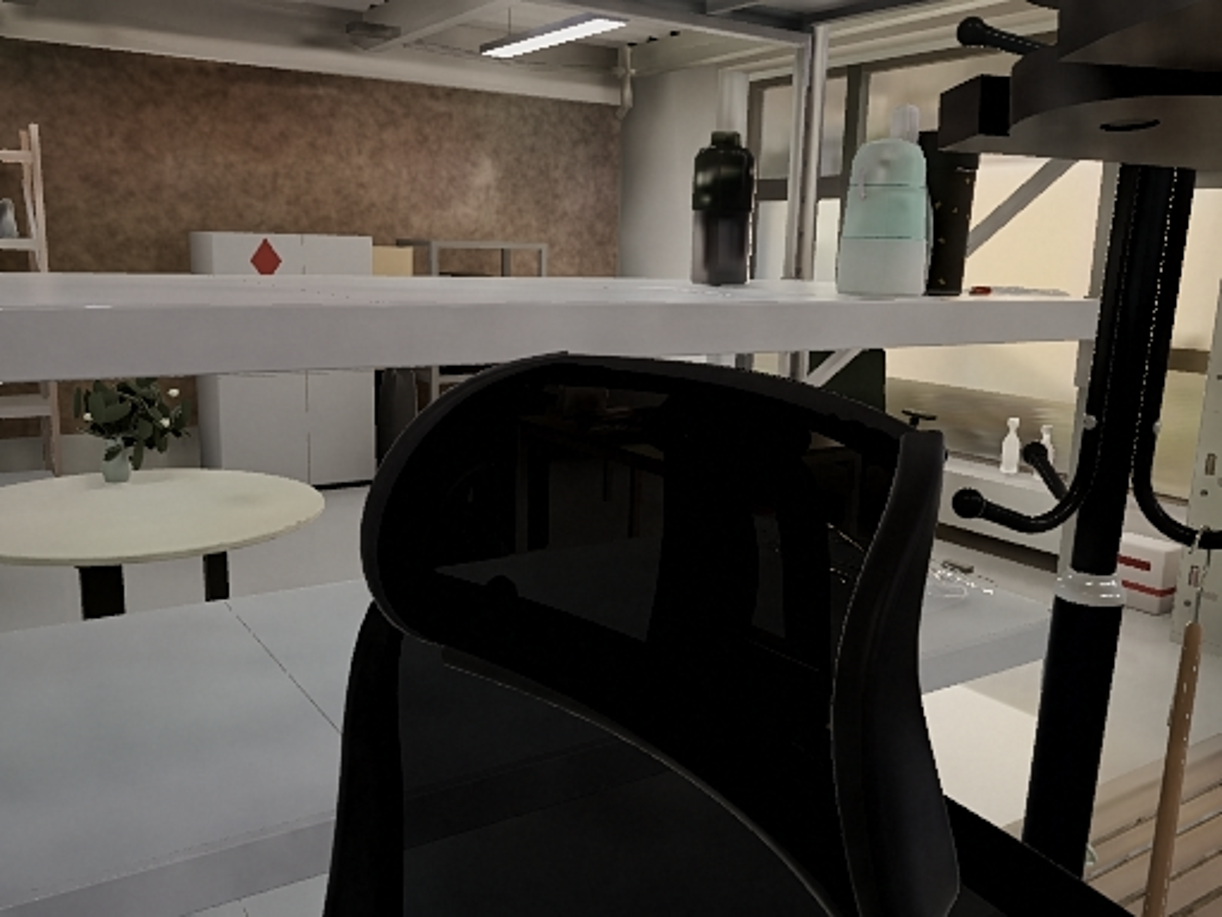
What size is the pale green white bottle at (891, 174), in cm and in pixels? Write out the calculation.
True span: about 23.5 cm
Endpoints: (881, 296), (898, 105)
Span in the image = sqrt((898 - 881)^2 + (296 - 105)^2) = 192 px
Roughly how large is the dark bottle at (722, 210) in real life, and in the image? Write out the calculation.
True span: about 20.4 cm
Endpoints: (721, 283), (725, 131)
Span in the image = sqrt((725 - 721)^2 + (283 - 131)^2) = 152 px
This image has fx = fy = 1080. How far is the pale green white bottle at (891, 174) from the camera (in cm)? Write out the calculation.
Distance from the camera = focal length * true span / span in the image = 1080 * 23.5 / 192 = 132.2 cm
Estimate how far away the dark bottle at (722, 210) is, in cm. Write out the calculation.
Distance from the camera = focal length * true span / span in the image = 1080 * 20.4 / 152 = 144.9 cm
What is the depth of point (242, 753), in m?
1.017
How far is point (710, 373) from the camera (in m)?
0.504
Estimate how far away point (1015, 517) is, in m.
0.752
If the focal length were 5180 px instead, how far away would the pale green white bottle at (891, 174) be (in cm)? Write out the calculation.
Distance from the camera = focal length * true span / span in the image = 5180 * 23.5 / 192 = 634.0 cm
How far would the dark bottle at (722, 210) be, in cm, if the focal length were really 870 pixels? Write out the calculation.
Distance from the camera = focal length * true span / span in the image = 870 * 20.4 / 152 = 116.8 cm
